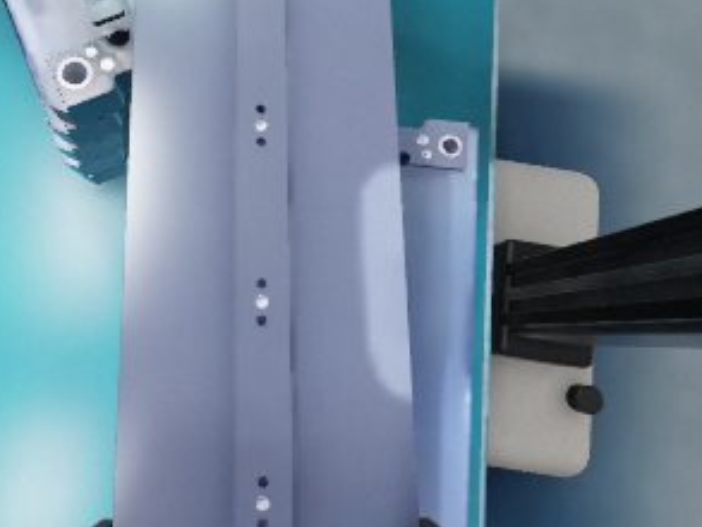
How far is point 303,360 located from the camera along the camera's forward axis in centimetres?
9.4

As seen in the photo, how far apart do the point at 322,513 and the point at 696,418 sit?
1.174 m

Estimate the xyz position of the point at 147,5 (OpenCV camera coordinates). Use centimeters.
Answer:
(-4.3, -5.3, 9.9)

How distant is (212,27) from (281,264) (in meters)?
0.051

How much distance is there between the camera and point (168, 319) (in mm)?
91

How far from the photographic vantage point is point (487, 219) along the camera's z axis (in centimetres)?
22.5

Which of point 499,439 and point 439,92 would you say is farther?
point 499,439

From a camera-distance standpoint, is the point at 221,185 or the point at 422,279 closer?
the point at 221,185

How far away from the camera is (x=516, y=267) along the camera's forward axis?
0.707 m

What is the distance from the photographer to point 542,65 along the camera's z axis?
111.6cm

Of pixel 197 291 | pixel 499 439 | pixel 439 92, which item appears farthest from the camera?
pixel 499 439

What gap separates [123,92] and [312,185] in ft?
0.285

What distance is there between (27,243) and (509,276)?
644 mm

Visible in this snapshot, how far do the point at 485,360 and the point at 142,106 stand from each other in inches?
6.53

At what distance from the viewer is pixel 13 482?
0.175 m

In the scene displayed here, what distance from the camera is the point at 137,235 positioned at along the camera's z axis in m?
0.093

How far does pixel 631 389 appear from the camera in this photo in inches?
41.37

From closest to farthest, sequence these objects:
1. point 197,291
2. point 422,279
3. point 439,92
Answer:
point 197,291 < point 422,279 < point 439,92

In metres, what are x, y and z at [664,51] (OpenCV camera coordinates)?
(0.633, -0.445, 1.173)

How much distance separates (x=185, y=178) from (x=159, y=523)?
6.2 centimetres

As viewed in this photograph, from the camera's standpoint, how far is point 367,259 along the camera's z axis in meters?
0.099

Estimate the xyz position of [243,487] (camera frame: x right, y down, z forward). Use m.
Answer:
(-0.019, 0.038, 0.088)

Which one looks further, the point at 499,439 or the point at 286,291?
the point at 499,439
